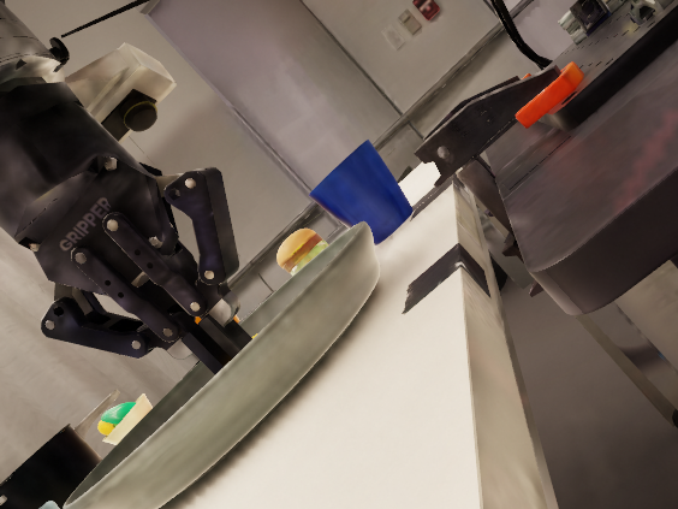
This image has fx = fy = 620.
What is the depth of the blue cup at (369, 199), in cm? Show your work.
True size ~ 8.1 cm
Edges: (336, 166), (399, 228)
Size in pixels = sqrt((399 - 336)**2 + (228 - 166)**2) = 88 px
Depth = focal length * true size / size in pixels = 620 * 8.1 / 88 = 57.1 cm
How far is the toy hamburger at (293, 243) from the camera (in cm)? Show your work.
True size ~ 6.0 cm
Edges: (277, 260), (308, 228)
Size in pixels = sqrt((308 - 277)**2 + (260 - 228)**2) = 45 px
Depth = focal length * true size / size in pixels = 620 * 6.0 / 45 = 82.7 cm
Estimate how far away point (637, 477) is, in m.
1.237
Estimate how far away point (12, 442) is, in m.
1.632
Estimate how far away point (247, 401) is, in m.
0.296
